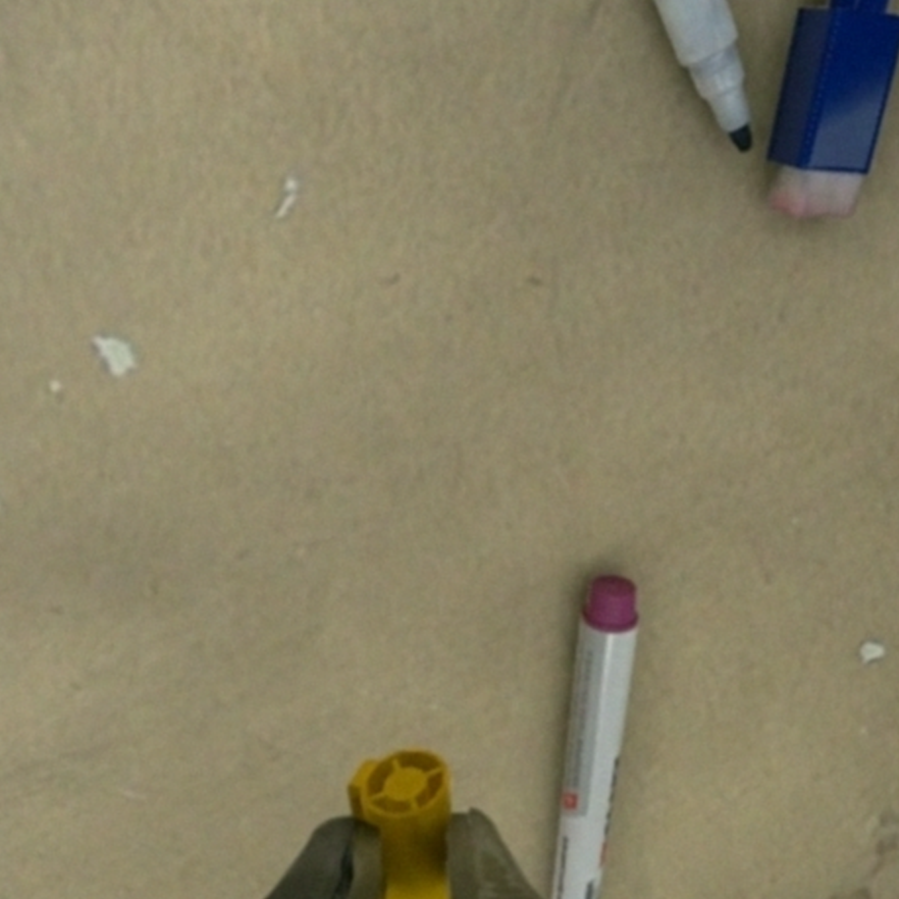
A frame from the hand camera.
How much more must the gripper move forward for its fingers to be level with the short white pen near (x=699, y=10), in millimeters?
Around 84 millimeters forward.
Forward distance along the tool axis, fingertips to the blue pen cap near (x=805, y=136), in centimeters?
That'd be 8.1 centimeters.
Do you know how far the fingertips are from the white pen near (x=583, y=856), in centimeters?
About 9.7 centimeters.
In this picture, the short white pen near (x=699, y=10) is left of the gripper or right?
It's right for the short white pen near (x=699, y=10).
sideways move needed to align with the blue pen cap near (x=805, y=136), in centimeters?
It comes to 6.2 centimeters to the right.
